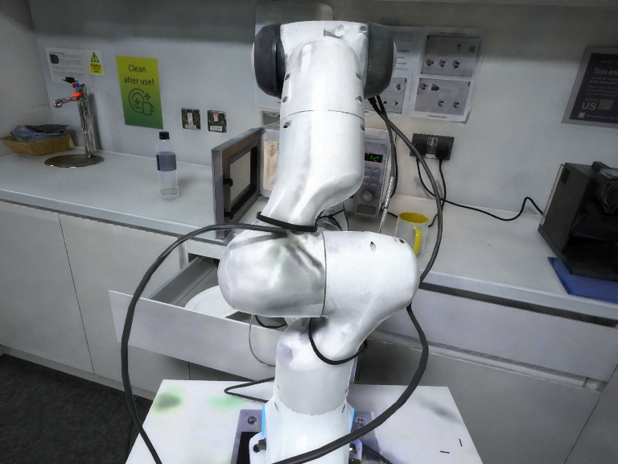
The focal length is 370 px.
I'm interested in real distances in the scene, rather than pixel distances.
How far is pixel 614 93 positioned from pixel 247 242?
133.8cm

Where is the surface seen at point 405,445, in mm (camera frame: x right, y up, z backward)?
(170, -376, -659)

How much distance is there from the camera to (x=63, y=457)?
1346mm

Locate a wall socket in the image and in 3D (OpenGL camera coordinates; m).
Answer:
(418,138), at (0.403, 0.347, -1.379)

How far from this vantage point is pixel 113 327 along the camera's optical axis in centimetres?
137.5

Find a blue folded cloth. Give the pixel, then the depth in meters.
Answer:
[20, 133], 1.582 meters

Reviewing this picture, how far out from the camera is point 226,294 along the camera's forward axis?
441 millimetres

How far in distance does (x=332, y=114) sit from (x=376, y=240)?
0.521 ft

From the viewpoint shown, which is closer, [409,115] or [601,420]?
[601,420]

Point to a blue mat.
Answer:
[588, 289]

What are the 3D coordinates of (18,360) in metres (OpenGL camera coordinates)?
(-1.359, -0.599, -1.741)

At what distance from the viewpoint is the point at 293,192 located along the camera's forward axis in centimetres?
43.6

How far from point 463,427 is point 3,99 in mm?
2032

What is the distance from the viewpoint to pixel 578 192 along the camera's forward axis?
3.252 feet

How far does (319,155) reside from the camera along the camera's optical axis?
0.431m

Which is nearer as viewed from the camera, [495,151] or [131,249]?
[131,249]

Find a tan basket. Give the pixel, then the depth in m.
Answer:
(35, 147), 1.584 m

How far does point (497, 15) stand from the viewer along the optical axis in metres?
1.177

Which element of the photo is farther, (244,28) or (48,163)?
(48,163)

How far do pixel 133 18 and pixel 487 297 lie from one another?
5.589ft

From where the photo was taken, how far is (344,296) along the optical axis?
438 millimetres

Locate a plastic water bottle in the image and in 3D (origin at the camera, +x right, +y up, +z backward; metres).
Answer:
(163, 156), at (-0.469, 0.243, -1.203)
